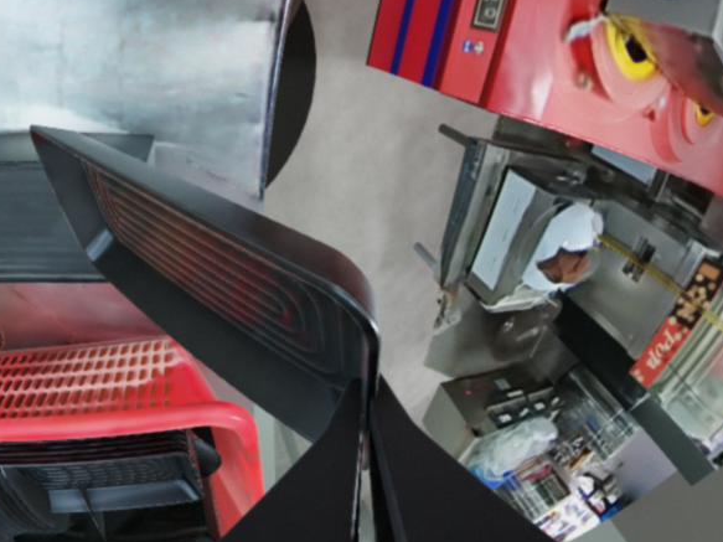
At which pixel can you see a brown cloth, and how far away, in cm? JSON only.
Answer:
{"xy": [571, 267], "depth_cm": 104.9}

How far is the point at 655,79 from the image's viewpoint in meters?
0.470

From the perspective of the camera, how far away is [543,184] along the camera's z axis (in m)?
1.067

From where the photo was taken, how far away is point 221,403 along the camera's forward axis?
29.3 cm

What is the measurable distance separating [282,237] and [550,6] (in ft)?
1.726

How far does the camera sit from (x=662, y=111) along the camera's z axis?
52.4cm

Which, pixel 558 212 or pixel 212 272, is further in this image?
pixel 558 212

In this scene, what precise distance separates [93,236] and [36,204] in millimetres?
69

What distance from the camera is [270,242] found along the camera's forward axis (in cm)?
8.2

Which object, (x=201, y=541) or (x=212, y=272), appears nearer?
(x=212, y=272)

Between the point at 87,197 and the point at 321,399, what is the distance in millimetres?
172

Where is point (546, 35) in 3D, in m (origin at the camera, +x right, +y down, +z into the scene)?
(0.242, -0.310, 0.429)

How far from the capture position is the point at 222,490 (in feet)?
1.813

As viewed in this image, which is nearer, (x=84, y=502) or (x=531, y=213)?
(x=84, y=502)

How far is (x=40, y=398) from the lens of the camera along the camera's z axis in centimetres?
27.2

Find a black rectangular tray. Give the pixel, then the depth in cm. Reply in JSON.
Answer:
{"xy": [205, 252], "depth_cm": 13.8}

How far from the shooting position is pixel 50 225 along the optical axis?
0.227 meters

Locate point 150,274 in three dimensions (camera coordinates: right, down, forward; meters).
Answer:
(-0.112, 0.002, 0.194)

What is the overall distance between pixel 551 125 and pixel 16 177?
0.625 m
